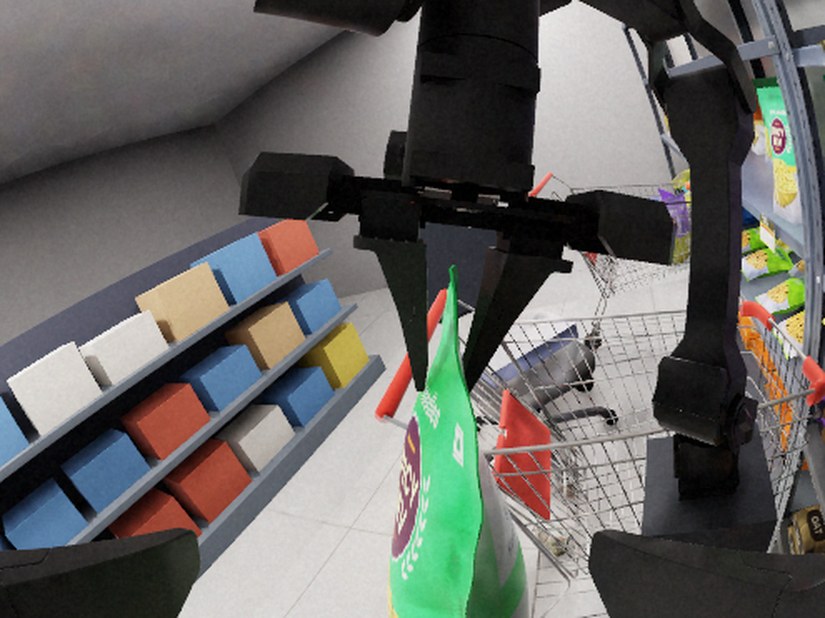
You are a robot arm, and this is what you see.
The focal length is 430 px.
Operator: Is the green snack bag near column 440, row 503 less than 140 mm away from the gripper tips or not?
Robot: Yes.
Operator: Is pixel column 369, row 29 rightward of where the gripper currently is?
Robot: No.
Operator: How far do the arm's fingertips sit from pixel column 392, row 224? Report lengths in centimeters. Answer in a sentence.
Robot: From the end effector fingertips to pixel column 392, row 224 it is 12.6 cm.
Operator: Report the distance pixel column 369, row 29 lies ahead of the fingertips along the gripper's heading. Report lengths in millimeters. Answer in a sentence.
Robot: The forward distance from the fingertips along the gripper's axis to pixel column 369, row 29 is 59 mm.
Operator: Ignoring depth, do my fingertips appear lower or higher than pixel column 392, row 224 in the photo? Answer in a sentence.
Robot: In the photo, the fingertips appear lower than pixel column 392, row 224.
